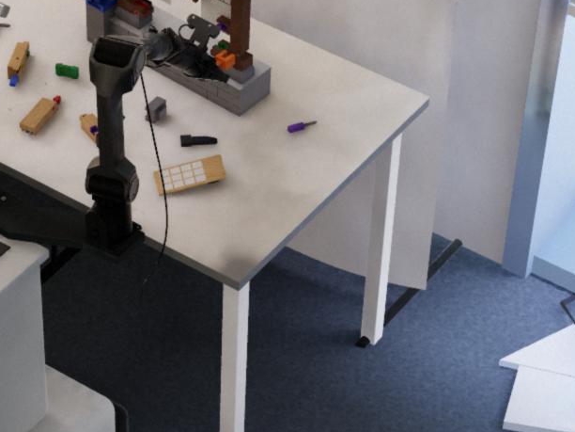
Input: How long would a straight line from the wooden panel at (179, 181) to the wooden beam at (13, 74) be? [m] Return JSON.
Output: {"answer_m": 0.51}
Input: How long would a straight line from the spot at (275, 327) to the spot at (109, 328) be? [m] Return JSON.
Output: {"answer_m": 0.41}
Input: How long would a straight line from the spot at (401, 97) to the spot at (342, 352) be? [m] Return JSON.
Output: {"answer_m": 0.76}
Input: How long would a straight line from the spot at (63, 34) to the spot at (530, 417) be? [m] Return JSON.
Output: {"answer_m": 1.42}
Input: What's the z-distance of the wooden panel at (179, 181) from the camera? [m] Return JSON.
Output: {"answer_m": 4.47}
